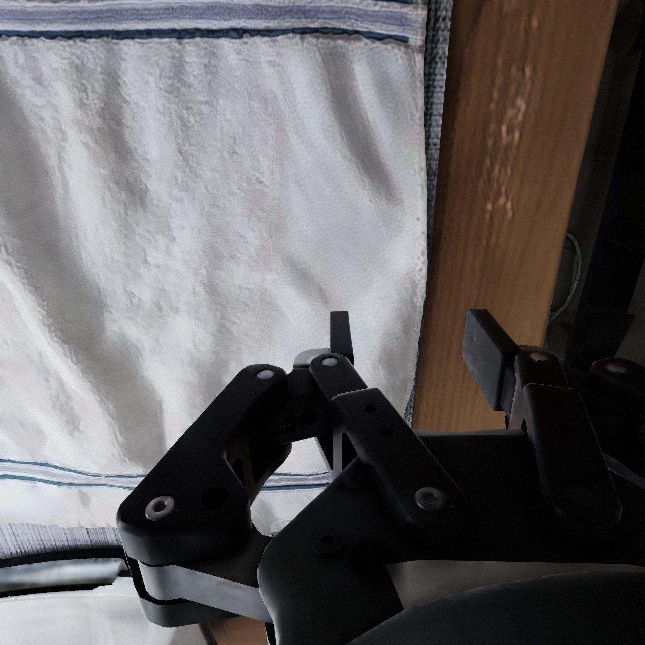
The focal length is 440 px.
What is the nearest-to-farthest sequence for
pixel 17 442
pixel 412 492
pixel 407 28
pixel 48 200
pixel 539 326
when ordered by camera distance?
pixel 412 492
pixel 407 28
pixel 48 200
pixel 539 326
pixel 17 442

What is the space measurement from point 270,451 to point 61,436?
0.181 meters

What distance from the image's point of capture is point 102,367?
0.222 m

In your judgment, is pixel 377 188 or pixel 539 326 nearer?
pixel 377 188

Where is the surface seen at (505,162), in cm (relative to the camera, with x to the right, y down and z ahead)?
(7.9, -6.9, 18.9)

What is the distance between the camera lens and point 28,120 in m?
0.182

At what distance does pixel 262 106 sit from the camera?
17.7 cm

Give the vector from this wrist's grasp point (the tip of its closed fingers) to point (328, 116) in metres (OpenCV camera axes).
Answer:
(-0.031, -0.086, 0.001)

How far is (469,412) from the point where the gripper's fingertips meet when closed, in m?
0.097

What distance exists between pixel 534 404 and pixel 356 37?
147 millimetres

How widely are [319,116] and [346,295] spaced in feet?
0.256

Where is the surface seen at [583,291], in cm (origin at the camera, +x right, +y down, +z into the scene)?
(45.8, -5.4, 76.6)

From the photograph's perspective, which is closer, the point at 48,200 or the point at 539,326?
the point at 48,200

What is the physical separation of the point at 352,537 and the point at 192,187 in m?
0.164

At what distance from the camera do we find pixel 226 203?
0.194m

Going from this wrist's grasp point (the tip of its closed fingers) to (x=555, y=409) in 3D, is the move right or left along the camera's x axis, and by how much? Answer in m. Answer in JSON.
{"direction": "right", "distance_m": 0.018}

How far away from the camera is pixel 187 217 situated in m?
0.197

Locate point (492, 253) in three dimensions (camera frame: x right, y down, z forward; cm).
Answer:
(8.0, -3.3, 20.6)

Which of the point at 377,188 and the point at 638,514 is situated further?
the point at 377,188

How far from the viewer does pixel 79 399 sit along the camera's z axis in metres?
0.230

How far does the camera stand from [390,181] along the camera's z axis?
18.6cm

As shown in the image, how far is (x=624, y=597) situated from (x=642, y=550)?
44 millimetres

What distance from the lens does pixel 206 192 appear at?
192mm

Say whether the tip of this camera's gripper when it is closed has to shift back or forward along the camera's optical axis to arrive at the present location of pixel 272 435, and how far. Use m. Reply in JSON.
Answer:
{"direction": "back", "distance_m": 0.050}

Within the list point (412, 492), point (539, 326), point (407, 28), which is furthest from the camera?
point (539, 326)

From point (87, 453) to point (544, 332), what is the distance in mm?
256

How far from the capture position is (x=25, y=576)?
11.02 inches
